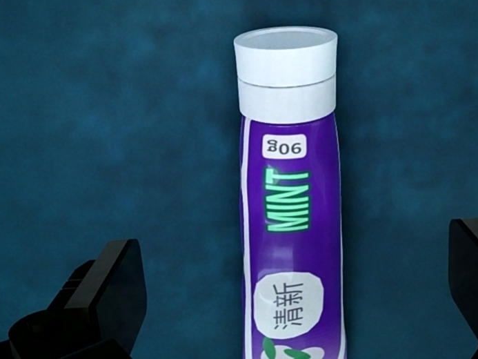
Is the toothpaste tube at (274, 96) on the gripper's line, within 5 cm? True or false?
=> true
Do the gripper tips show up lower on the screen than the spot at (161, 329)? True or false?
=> false
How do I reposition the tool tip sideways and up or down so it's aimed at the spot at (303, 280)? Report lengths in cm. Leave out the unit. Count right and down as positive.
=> (+0.7, +3.3)
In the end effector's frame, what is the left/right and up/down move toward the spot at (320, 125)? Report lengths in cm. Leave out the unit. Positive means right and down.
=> (+1.0, -2.7)
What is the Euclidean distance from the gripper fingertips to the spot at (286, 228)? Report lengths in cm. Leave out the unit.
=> 4.4
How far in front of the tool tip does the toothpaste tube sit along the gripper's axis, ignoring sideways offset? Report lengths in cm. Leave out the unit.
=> 3.4
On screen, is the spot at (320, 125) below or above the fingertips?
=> above
